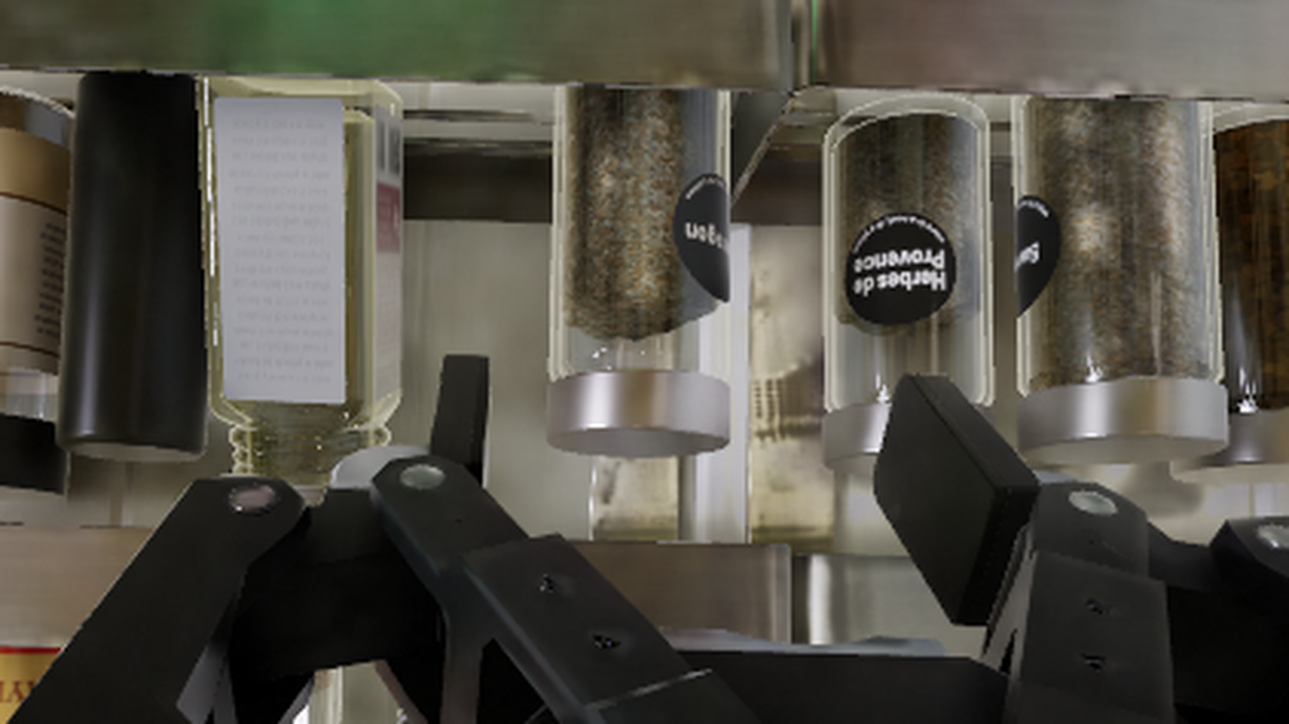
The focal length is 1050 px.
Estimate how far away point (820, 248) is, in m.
0.311
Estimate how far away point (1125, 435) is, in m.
0.226
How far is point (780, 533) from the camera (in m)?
0.303
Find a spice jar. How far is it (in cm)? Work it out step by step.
Location: (1110, 401)
Edges: (1116, 98), (1123, 463)
Span in pixels = sqrt((1123 - 1116)**2 + (463 - 98)**2) = 365 px
True span ~ 8.2 cm
Depth = focal length * true span / span in pixels = 1050 * 8.2 / 365 = 23.6 cm
